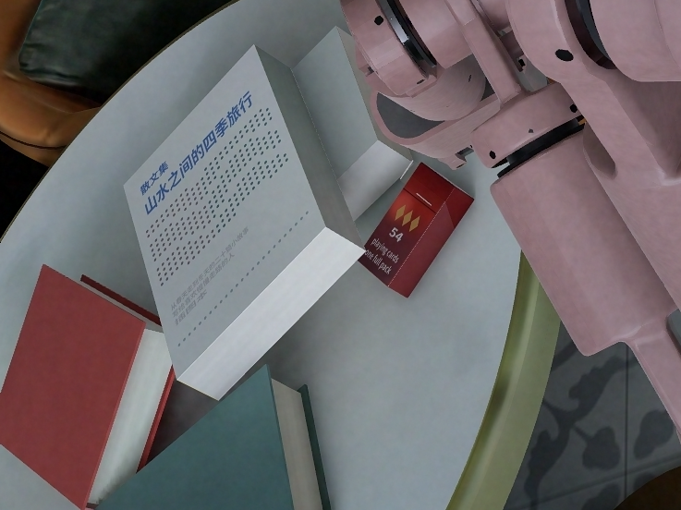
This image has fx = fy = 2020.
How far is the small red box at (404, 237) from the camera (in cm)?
148.6
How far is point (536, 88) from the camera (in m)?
1.130
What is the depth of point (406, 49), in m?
0.933
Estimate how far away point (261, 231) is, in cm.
149.7
